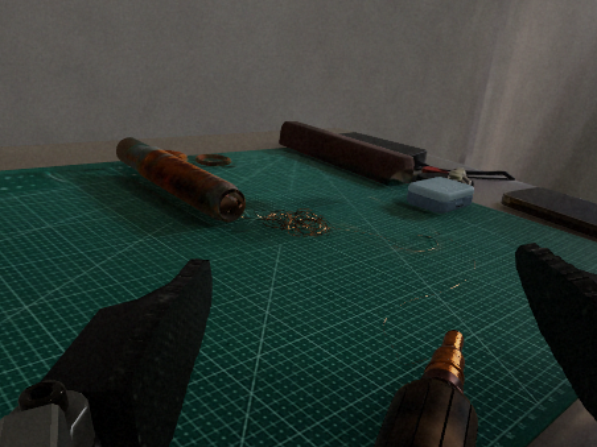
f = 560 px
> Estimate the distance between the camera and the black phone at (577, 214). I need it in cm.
The camera is 51.8 cm from the black phone at (577, 214).
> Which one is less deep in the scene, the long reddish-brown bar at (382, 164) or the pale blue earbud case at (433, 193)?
That's the pale blue earbud case.
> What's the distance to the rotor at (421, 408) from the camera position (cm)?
18.8 cm.
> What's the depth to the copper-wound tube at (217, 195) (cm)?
That's 41.1 cm.
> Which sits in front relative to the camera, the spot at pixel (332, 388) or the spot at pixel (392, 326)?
Closer: the spot at pixel (332, 388)
